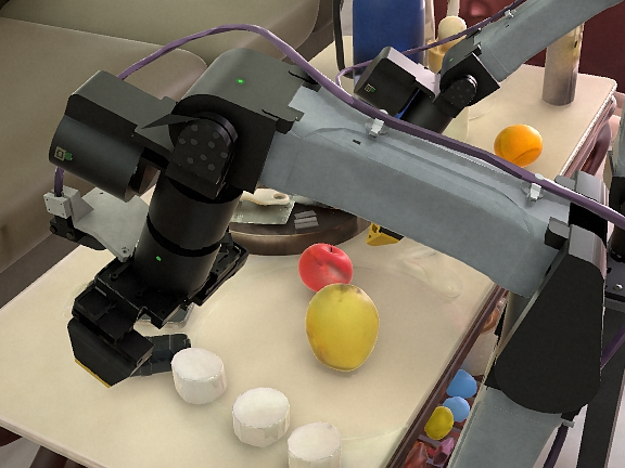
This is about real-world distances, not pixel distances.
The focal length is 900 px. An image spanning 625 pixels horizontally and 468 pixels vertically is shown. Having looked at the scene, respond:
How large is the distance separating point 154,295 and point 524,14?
625 millimetres

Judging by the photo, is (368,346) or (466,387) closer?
(368,346)

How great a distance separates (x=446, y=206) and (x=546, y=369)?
0.394ft

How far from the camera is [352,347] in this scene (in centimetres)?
109.3

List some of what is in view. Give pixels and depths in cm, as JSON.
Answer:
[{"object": "yellow mango", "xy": [341, 314], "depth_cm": 108.7}, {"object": "red apple", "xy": [317, 263], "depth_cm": 120.2}]

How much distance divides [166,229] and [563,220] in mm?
256

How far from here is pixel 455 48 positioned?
1138mm

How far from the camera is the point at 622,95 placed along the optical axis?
2519 millimetres

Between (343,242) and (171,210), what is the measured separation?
763 millimetres

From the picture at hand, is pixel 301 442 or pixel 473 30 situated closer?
pixel 301 442

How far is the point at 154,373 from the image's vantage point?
113.2 centimetres

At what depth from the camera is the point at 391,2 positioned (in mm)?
1346

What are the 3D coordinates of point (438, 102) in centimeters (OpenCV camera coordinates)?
(15.6, -16.3, 111.8)

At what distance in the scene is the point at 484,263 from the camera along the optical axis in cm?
54.7

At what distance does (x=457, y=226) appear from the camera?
1.774 feet

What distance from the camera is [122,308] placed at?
2.109 ft

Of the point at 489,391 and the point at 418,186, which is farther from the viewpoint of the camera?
the point at 489,391

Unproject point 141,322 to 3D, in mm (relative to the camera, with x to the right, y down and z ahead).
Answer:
(-231, 119, 1207)
